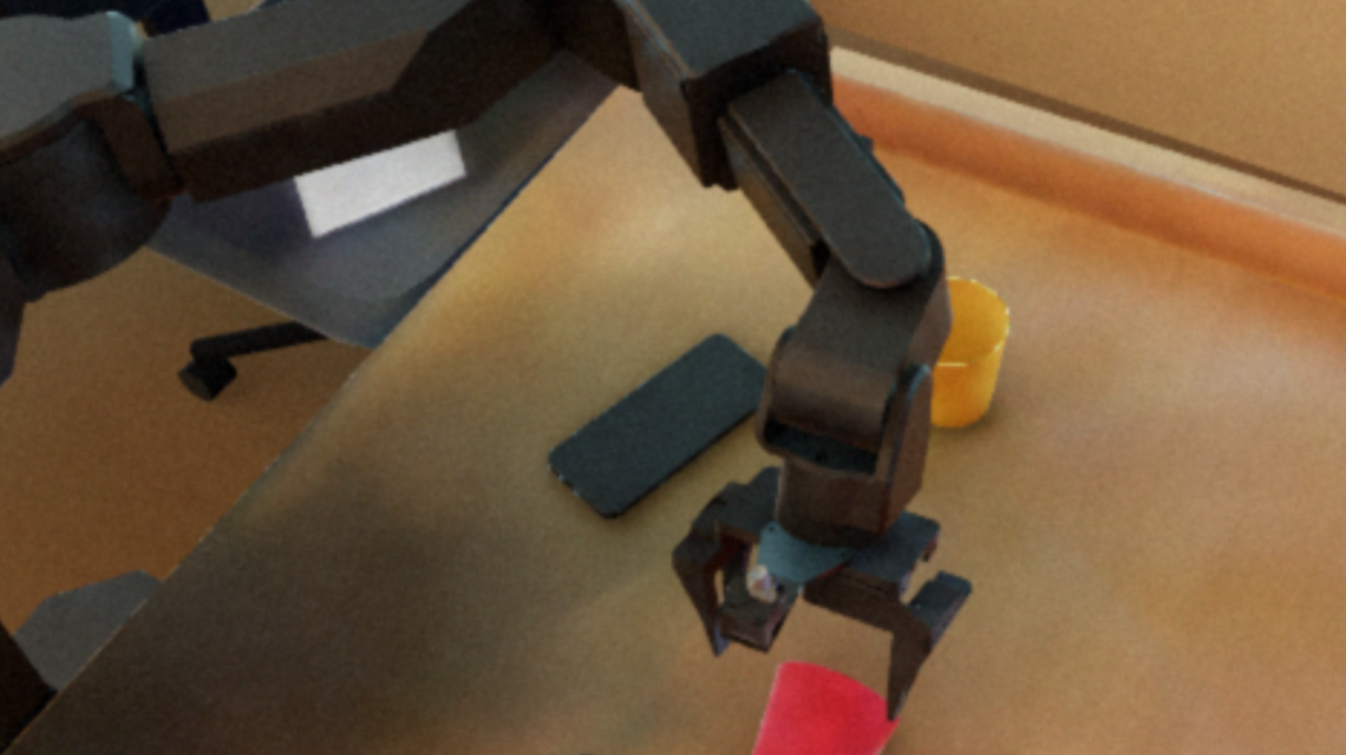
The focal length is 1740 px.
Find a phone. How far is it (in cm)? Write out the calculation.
Location: (687, 401)
Edges: (573, 492), (753, 357)
Size in pixels = √((753 - 573)² + (492 - 357)²) = 225 px
Physical size ≈ 15.9 cm
Depth = focal length · physical size / size in pixels = 1740 · 15.9 / 225 = 123.0 cm
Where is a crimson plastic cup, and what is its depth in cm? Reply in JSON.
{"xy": [808, 704], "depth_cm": 97.1}
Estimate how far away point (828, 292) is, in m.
0.859
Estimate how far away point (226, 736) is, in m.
1.048
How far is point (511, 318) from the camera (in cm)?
127.4
